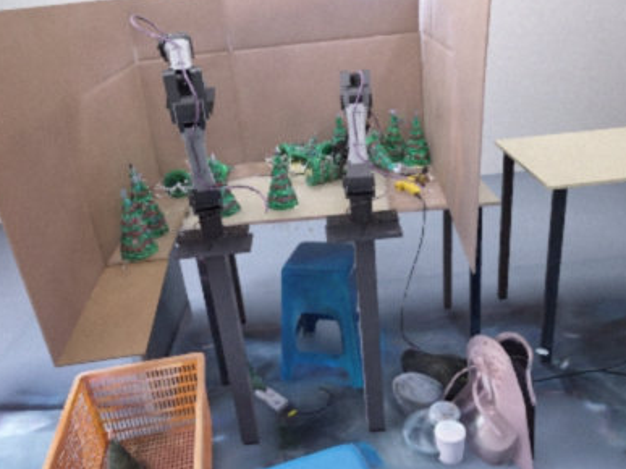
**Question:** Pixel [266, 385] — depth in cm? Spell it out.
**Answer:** two hundred twelve centimetres

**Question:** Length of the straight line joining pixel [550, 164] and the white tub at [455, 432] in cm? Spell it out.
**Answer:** ninety-seven centimetres

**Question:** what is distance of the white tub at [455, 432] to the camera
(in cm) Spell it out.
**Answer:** one hundred sixty-seven centimetres

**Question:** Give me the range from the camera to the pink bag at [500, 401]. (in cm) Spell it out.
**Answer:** one hundred sixty-six centimetres

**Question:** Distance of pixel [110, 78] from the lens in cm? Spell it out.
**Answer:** one hundred seventy-four centimetres

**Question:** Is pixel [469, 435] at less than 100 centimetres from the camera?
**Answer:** no

